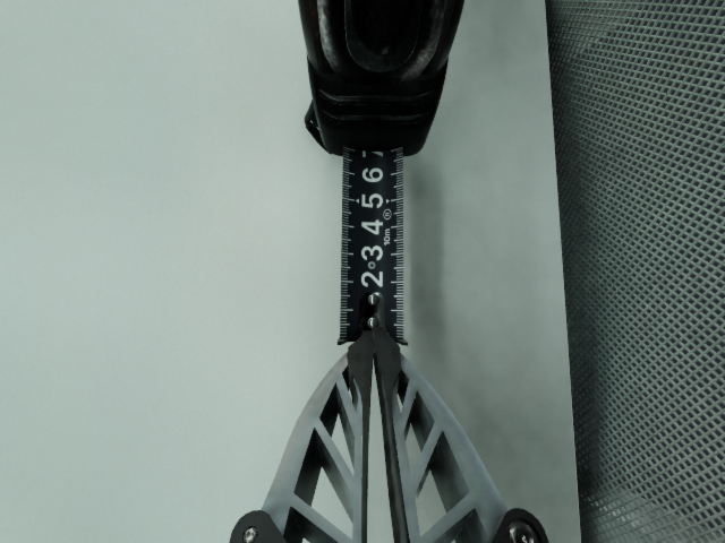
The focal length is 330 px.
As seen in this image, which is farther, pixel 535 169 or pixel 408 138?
pixel 535 169

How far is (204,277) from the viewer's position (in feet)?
0.766

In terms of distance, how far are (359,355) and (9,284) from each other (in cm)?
27.9

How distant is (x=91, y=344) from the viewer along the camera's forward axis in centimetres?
22.8

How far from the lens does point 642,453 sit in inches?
8.03

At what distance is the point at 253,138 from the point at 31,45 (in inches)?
7.44

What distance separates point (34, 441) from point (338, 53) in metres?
0.305

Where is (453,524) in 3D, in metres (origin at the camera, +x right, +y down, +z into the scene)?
(0.018, 0.051, 0.066)

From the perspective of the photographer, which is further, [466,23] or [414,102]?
[466,23]

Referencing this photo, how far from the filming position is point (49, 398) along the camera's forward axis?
22.4cm

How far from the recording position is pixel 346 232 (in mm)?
121

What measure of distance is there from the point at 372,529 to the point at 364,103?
248mm

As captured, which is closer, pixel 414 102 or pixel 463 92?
pixel 414 102

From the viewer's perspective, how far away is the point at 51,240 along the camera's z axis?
0.236m

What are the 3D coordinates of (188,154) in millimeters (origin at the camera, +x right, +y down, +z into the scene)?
(-128, -87, 244)

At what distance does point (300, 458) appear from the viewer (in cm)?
7.6

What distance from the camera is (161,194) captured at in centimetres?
24.0
